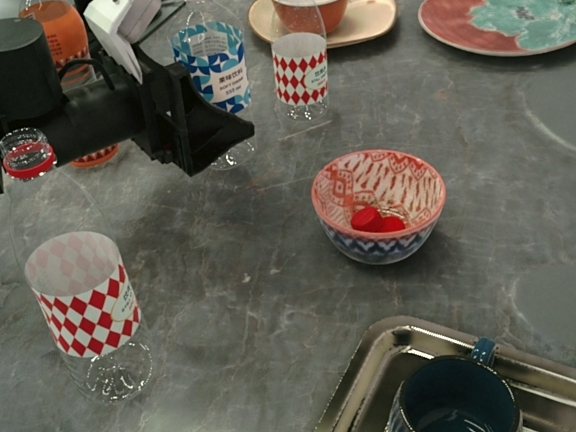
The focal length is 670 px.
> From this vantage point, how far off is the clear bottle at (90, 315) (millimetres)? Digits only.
439
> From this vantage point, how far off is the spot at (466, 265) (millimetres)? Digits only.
583
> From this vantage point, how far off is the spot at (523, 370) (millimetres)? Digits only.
486
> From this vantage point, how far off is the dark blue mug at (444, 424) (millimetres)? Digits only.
464
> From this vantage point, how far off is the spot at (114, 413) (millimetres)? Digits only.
501
